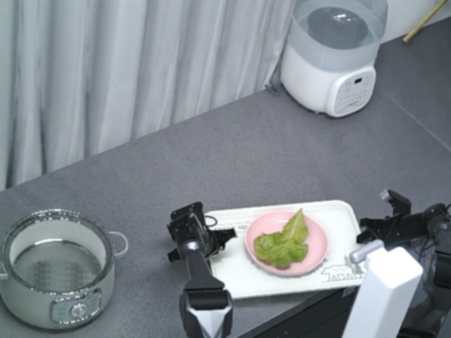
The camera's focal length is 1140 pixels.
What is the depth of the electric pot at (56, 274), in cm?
255.1
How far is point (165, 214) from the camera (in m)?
2.771
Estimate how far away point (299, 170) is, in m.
2.959
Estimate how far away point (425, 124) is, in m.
3.179
